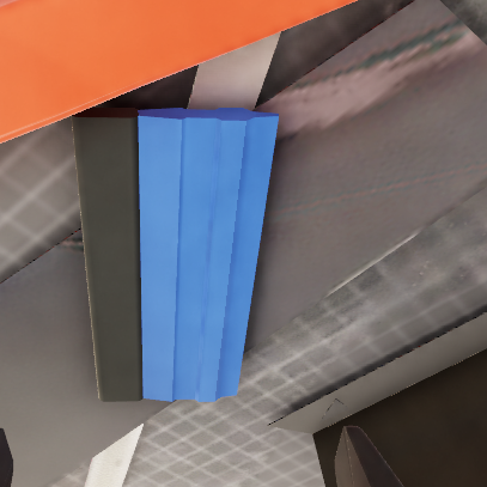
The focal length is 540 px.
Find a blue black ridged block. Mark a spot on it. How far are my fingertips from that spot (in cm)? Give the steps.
Where the fingertips would meet: pixel (173, 442), depth ≈ 10.9 cm
Blue black ridged block: pixel (207, 194), depth ≈ 11.9 cm
Forward = object depth - fingertip depth = 11.9 - 10.9 = 1.0 cm
Right of the fingertips ≈ 0.7 cm
Down from the fingertips ≈ -5.0 cm
Straight-line distance = sqrt(forward^2 + right^2 + down^2) = sqrt(1.0^2 + 0.7^2 + (-5.0)^2) = 5.1 cm
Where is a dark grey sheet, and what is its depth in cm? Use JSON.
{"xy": [418, 108], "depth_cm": 11.5}
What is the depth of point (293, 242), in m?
0.136
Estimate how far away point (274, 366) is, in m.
0.173
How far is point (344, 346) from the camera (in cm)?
16.8
